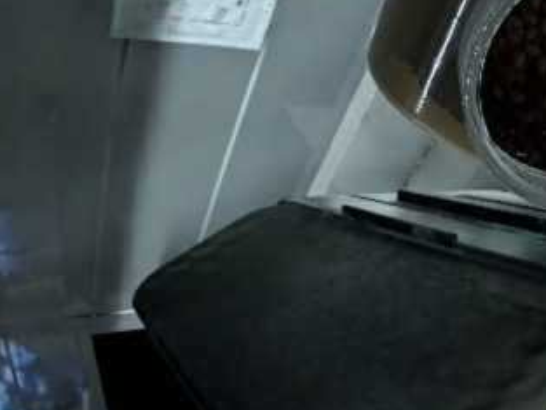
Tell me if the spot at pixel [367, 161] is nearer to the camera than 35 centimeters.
Nope
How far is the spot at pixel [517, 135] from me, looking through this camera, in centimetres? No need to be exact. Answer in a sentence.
Seen from the camera, the spot at pixel [517, 135] lies at a depth of 27 centimeters.
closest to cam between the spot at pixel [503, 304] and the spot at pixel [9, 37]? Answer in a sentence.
Of the spot at pixel [503, 304] and the spot at pixel [9, 37], the shallower in depth is the spot at pixel [503, 304].
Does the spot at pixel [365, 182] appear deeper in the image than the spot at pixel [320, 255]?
Yep
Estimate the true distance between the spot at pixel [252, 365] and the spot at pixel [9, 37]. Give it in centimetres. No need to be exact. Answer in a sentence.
The Euclidean distance from the spot at pixel [252, 365] to the spot at pixel [9, 37] measures 24 centimeters.
